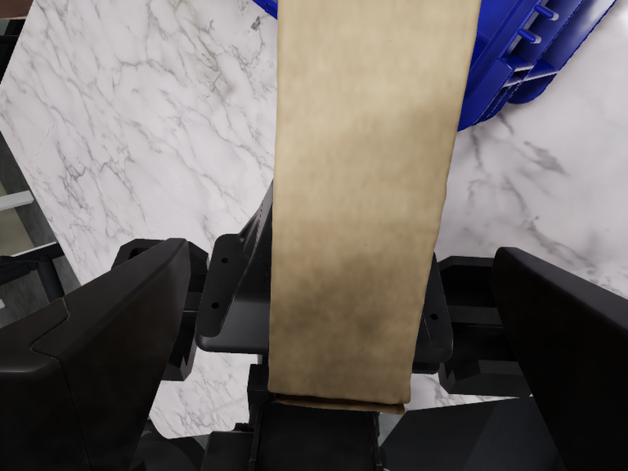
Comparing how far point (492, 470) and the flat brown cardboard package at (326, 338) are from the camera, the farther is point (492, 470).
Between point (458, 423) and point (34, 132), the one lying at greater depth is point (34, 132).
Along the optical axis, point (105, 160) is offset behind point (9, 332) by 63.1 centimeters.
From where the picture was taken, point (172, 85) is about 55.6 centimeters away.
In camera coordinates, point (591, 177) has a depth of 32.8 centimeters.
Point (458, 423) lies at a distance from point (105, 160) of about 61.2 centimeters.
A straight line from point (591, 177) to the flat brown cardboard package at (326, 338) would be 30.5 centimeters long.
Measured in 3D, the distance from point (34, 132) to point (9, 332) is 87.6 centimeters.
